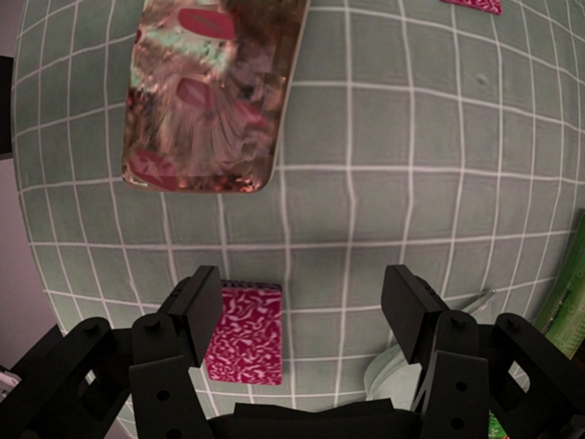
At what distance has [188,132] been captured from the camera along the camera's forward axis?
0.12 m

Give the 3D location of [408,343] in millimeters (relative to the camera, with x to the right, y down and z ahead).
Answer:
(39, 41, 80)

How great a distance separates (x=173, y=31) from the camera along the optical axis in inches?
3.89

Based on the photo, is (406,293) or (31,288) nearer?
(406,293)

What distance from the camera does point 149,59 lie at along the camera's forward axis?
0.337 feet

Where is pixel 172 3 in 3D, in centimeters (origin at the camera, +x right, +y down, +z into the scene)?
(-5.8, -10.4, 9.5)

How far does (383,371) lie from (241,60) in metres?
0.21

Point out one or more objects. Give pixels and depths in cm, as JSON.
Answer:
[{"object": "brown patterned box", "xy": [217, 78], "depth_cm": 10.7}]

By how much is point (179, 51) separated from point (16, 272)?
1.79 m

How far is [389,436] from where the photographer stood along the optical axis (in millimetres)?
35

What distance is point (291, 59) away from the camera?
0.353 feet

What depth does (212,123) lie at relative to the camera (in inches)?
4.46

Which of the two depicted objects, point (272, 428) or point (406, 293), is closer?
point (272, 428)

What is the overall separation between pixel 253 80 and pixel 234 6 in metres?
0.04

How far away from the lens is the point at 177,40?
0.10 metres

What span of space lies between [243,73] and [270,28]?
0.079ft

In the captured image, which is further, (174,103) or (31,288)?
(31,288)

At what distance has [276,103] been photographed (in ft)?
0.36
